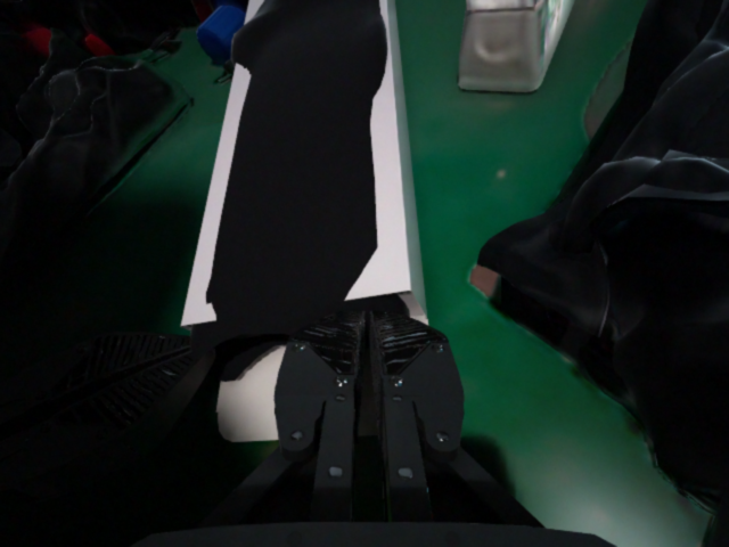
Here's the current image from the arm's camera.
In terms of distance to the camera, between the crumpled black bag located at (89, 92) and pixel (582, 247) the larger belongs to the crumpled black bag located at (89, 92).
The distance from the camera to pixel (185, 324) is 199 millimeters.
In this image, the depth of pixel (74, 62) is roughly 387 millimeters.
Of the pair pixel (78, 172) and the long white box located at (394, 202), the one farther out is pixel (78, 172).
